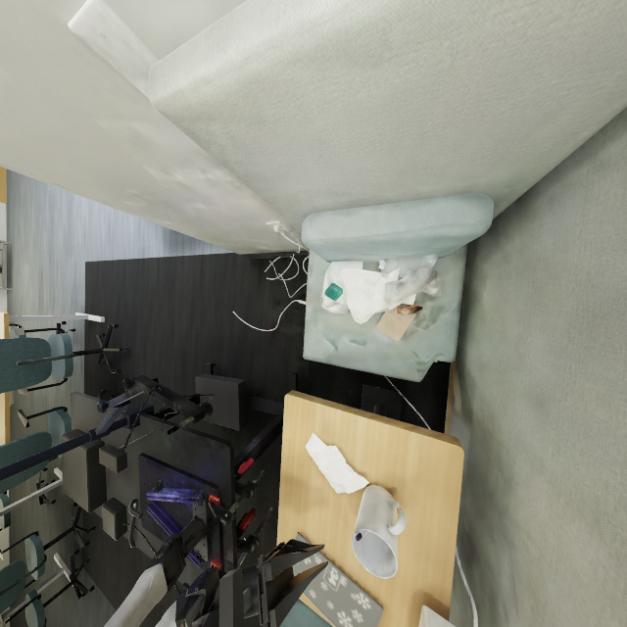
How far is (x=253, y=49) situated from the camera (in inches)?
8.50

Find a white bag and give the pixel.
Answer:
(367, 303)

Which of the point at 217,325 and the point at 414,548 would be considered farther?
the point at 217,325

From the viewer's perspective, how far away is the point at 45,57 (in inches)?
11.82

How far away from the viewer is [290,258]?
144.3 centimetres

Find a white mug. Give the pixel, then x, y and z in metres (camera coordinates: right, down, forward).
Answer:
(386,529), at (0.152, 0.451, 0.390)

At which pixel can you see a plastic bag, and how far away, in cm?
(419, 276), 60.2 cm

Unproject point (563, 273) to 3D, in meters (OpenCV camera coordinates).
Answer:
(0.437, -0.069, 0.326)

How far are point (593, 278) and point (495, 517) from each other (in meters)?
0.574

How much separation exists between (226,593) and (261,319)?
135.5 cm

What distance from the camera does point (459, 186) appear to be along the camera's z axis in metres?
0.428

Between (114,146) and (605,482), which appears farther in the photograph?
(114,146)

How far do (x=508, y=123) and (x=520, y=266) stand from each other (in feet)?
0.989

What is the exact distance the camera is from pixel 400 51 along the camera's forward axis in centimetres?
20.9

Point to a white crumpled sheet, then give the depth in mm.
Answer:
[333,473], 525 mm

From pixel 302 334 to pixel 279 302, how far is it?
1.042 ft

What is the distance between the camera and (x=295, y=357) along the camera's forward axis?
4.727 feet

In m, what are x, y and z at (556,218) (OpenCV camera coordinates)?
(0.455, -0.177, 0.349)

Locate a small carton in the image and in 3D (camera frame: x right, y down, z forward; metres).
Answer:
(391,319), at (0.290, 0.024, 0.697)

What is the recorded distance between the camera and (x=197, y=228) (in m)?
1.006

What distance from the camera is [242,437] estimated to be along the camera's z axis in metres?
1.658

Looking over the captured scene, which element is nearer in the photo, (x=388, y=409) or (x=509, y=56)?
(x=509, y=56)
